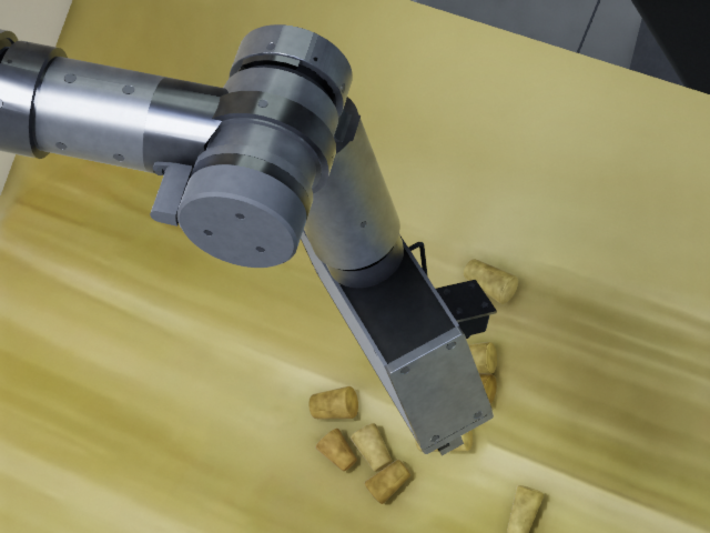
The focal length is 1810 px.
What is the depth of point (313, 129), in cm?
81.2
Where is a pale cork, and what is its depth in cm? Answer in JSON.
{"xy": [364, 438], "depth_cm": 129.8}
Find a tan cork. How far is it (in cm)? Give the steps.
Pixel: (498, 288)
Edges: (464, 267), (514, 292)
Apparent size = √((514 − 464)² + (292 − 267)²) = 56 px
Real size ≈ 4.0 cm
Distance = focal length × real size / apparent size = 1810 × 4.0 / 56 = 129.3 cm
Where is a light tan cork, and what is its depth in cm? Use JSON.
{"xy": [520, 504], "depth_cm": 125.0}
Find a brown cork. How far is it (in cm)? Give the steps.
Pixel: (384, 485)
Edges: (371, 495), (403, 463)
Apparent size = √((403 − 371)² + (495 − 463)²) = 45 px
Real size ≈ 3.2 cm
Distance = focal length × real size / apparent size = 1810 × 3.2 / 45 = 128.7 cm
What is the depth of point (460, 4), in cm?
217.6
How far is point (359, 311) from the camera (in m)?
0.945
